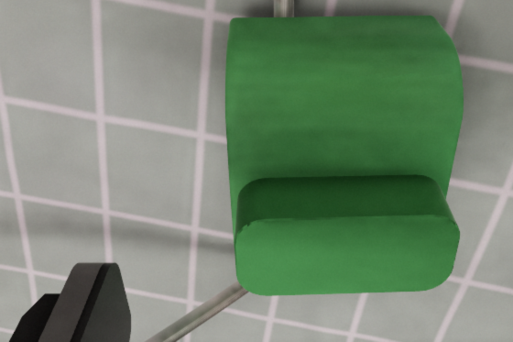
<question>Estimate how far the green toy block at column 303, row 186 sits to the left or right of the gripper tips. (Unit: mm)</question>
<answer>Left: 6 mm</answer>
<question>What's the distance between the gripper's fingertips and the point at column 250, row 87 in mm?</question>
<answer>53 mm</answer>
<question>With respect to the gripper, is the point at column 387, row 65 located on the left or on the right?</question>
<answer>Right</answer>
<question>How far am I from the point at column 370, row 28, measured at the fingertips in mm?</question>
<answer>73 mm</answer>
